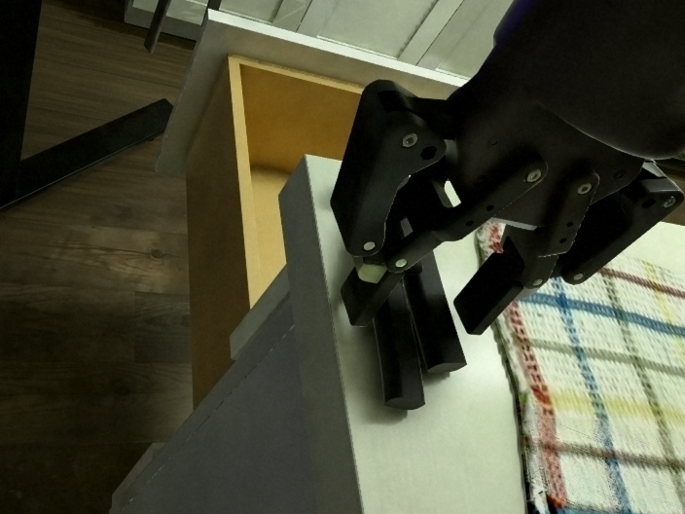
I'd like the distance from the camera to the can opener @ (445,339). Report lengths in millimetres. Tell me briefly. Approximately 278 mm.
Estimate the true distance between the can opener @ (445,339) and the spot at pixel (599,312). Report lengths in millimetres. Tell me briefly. That's roughly 130 mm.
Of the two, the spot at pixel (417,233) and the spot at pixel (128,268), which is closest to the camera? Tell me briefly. The closer one is the spot at pixel (417,233).
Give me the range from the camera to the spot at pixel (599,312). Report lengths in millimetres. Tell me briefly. It's roughly 357 mm from the lens.
